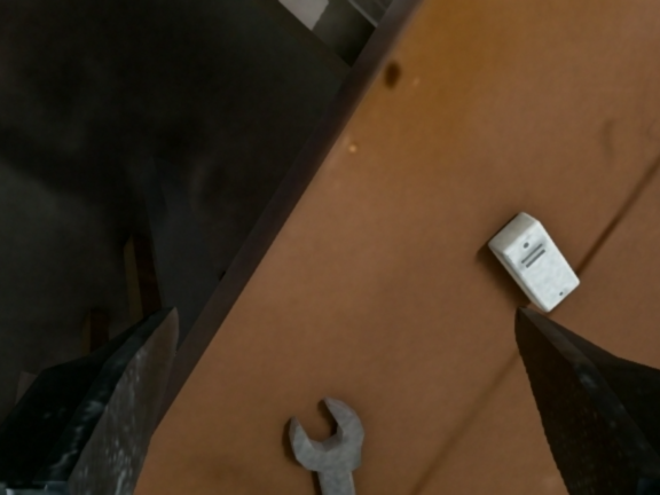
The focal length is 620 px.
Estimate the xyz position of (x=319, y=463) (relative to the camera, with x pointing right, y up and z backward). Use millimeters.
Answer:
(-5, -101, -289)

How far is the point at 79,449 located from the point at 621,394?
0.08 metres

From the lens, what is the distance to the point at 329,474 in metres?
0.29

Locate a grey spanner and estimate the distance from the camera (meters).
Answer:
(346,450), 0.292 meters

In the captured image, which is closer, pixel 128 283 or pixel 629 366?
pixel 629 366

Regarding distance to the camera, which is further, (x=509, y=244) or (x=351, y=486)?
(x=351, y=486)

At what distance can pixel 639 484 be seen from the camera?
0.249 feet

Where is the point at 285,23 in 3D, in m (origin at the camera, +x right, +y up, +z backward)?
(-0.022, 0.113, -0.312)

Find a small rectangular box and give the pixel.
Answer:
(536, 246)

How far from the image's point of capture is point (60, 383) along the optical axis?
9.5 cm

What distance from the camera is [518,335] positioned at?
0.432 feet

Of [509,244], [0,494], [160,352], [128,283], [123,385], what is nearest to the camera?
[0,494]

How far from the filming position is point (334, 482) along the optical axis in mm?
299

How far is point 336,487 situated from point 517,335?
19.8cm

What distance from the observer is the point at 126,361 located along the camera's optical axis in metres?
0.10

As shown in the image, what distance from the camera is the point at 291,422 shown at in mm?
280

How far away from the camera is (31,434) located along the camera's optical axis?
0.08m

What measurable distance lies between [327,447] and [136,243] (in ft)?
2.43
